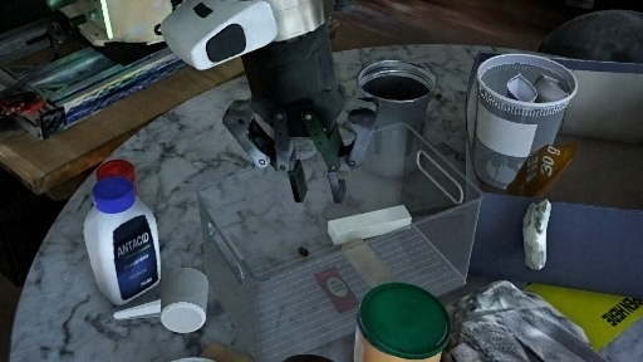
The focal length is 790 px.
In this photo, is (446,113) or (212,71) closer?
(446,113)

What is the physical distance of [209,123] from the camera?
1.092 meters

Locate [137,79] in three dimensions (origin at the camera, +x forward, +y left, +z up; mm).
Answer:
(1201, 280, 154)

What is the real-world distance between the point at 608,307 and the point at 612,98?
323 mm

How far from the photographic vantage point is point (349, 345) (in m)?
0.794

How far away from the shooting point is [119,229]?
0.768 metres

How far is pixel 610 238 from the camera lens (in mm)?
800

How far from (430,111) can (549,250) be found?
1.170 feet

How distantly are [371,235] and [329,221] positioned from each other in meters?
0.051

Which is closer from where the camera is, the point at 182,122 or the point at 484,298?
the point at 484,298

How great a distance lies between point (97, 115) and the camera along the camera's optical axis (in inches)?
45.33

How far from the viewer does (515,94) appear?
3.105ft

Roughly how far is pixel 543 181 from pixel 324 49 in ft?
1.204

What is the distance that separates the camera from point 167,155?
1034 millimetres

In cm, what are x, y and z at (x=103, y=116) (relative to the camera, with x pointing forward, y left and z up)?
(114.9, 31.7, 9.4)

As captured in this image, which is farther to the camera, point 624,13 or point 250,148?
point 624,13

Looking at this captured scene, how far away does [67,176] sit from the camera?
1.077 m

